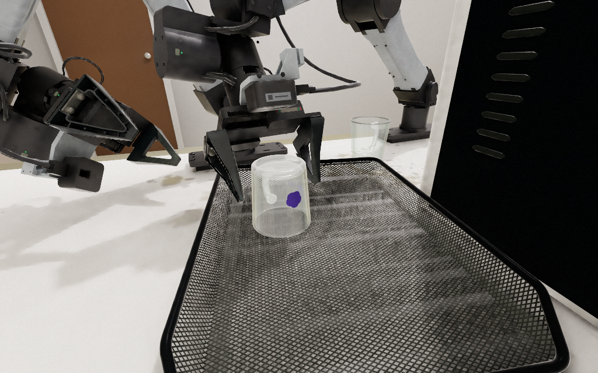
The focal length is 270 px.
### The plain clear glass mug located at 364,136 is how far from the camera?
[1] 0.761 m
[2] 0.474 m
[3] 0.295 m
[2]

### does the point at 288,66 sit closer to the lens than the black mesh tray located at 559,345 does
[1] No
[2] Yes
[1]

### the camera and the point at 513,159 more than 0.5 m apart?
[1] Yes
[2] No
[2]

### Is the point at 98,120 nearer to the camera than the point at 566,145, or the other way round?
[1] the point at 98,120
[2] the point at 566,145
[2]

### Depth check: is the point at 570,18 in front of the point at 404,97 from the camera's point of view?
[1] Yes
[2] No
[1]

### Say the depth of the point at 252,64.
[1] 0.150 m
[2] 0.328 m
[2]

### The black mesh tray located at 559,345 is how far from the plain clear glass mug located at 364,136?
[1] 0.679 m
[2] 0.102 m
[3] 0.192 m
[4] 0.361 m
[4]

